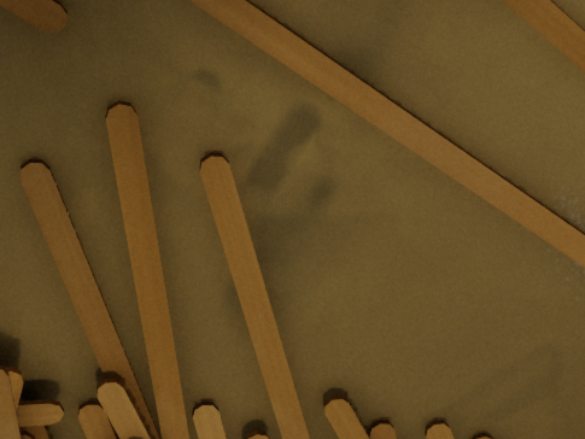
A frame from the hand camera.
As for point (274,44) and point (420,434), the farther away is point (420,434).
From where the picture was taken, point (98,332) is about 11.3 in away.
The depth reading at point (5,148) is 10.4 in.
